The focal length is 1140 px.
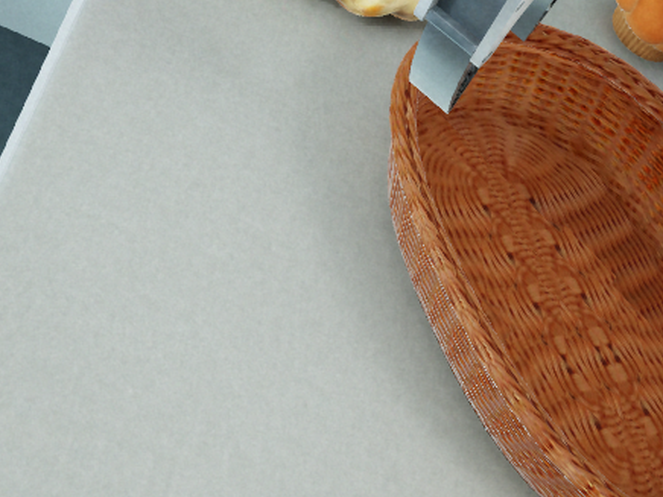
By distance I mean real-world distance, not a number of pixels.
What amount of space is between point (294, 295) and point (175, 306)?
0.067m

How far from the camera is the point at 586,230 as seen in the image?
0.712 meters

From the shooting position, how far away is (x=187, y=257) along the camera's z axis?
58.5 cm

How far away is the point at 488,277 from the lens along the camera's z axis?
657mm

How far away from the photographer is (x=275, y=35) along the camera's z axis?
2.297ft

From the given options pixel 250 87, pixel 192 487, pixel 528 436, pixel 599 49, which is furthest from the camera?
pixel 599 49

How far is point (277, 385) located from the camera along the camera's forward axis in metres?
0.566

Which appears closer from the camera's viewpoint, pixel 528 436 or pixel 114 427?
pixel 114 427

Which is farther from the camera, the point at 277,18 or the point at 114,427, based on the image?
the point at 277,18

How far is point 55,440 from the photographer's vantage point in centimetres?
50.4

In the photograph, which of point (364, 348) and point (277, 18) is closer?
point (364, 348)

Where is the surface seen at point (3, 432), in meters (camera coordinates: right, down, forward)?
(-0.142, 0.080, 0.496)

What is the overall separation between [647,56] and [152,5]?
379 mm

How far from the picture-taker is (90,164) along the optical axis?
59.1cm

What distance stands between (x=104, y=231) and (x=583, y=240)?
0.986ft

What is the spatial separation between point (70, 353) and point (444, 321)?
7.49 inches

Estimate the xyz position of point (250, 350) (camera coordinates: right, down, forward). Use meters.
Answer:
(-0.041, 0.051, 0.570)

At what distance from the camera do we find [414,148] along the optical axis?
60.0 cm

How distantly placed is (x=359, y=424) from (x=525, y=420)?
0.086 m

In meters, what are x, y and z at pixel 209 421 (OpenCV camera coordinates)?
(-0.058, 0.082, 0.540)

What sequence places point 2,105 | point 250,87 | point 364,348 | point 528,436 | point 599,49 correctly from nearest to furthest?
point 528,436, point 364,348, point 250,87, point 599,49, point 2,105

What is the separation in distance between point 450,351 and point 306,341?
7.6 cm

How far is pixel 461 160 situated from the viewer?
2.297 ft
